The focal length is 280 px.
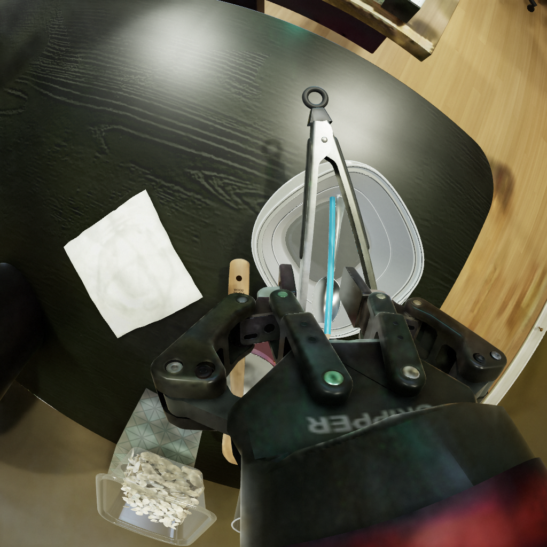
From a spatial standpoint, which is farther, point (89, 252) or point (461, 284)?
point (461, 284)

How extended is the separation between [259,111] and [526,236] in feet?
5.236

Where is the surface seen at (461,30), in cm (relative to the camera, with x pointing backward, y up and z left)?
(-75.7, 120.2, -92.7)

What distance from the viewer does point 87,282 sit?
1.129ft

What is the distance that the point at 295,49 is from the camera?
269 mm

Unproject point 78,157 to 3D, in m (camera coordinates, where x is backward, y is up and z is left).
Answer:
(-0.296, 0.162, 0.272)

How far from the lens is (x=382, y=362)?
0.089m

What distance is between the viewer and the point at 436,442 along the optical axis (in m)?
0.033

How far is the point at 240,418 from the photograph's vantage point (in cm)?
6.8

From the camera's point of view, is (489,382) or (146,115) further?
(146,115)

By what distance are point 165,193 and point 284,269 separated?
9.22 inches

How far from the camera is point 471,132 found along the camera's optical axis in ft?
3.015

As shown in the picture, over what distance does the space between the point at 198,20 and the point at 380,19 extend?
231 millimetres

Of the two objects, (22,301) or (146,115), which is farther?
(22,301)

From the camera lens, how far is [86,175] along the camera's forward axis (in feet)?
0.997

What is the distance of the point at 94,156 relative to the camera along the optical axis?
0.298m

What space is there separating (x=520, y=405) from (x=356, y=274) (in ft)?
6.365
